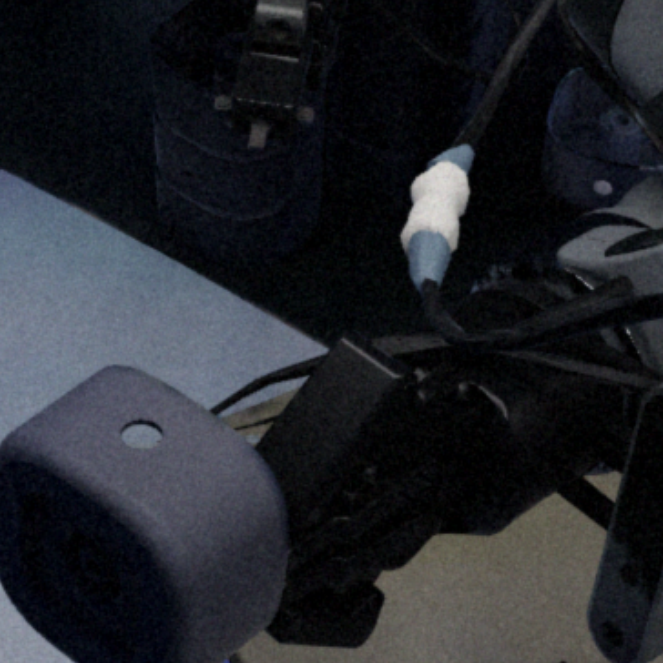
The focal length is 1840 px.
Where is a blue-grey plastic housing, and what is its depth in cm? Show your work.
Location: (164, 572)
Opposite edges: (42, 411), (234, 652)
Span in pixels = sqrt((234 - 42)^2 + (652 - 411)^2) = 308 px
Physical span ≈ 8.8 cm
Distance from the camera = focal length * physical span / span in pixels = 1840 * 8.8 / 308 = 52.6 cm
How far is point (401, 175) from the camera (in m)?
1.014
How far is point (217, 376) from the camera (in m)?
0.939
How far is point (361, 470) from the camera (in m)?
0.586
